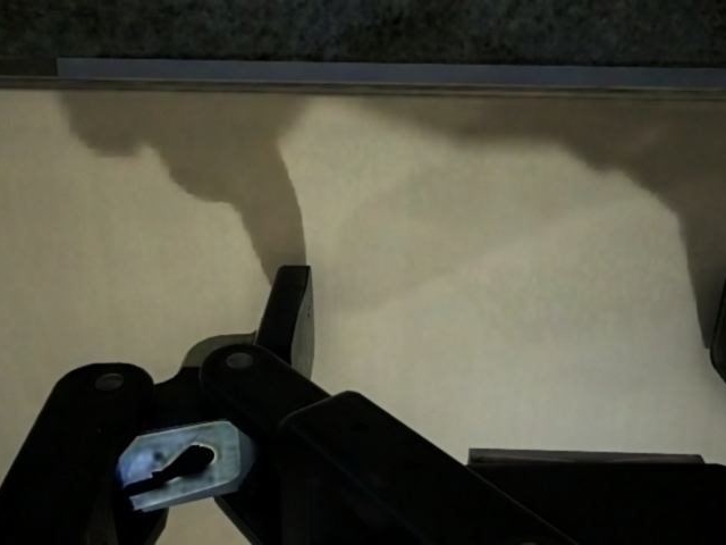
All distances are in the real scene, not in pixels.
The distance of the point at (436, 433) from the point at (290, 537) is about 78 millimetres.
The distance of the point at (488, 474) from the point at (568, 246) is about 77 millimetres.
The distance of the point at (670, 63) from the point at (545, 100) is about 346 millimetres.
The point at (568, 246) is at a depth of 157 millimetres.
In camera coordinates, the point at (290, 537) has a depth of 99 millimetres.
Relative to the camera, the point at (545, 100) sits at a depth of 149 millimetres.
The point at (670, 63) has a depth from the camera of 446 millimetres.
The point at (488, 474) lies at roughly 92 millimetres from the camera.
